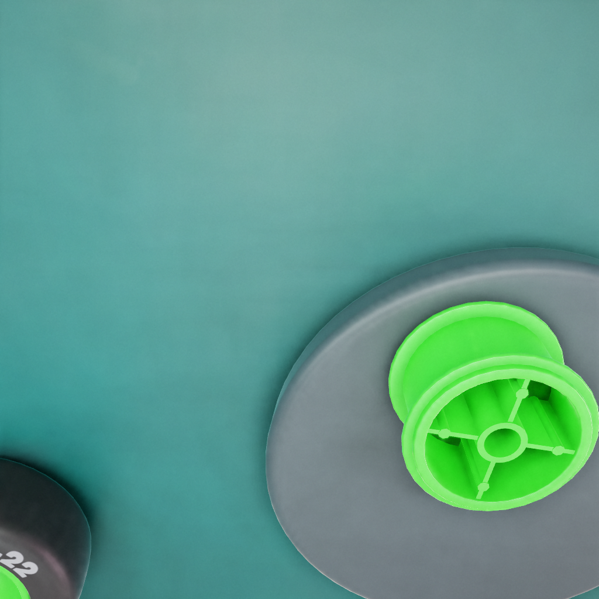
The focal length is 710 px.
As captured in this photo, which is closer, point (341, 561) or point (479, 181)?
point (479, 181)

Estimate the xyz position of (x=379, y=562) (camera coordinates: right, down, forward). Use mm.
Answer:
(19, 63, 170)

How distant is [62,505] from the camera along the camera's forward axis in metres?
0.17

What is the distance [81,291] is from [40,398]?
0.03 m

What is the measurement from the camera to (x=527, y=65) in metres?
0.13

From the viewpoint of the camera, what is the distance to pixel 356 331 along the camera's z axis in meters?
0.14

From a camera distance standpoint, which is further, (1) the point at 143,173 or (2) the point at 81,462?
(2) the point at 81,462

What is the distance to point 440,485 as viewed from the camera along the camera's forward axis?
12.8 cm

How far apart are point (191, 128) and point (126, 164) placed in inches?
0.56

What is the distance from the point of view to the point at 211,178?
0.14 metres

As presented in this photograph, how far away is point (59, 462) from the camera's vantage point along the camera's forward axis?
170 millimetres

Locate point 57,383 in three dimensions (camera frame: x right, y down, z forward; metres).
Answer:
(-0.054, 0.019, 0.158)

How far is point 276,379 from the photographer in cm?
15.9

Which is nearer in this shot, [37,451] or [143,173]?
[143,173]

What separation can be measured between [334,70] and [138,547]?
0.425 feet

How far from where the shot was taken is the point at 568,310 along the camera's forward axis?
0.14 metres

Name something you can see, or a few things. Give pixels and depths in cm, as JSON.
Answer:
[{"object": "green hub", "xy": [498, 399], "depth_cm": 12.7}]

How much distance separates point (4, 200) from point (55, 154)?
0.047 ft
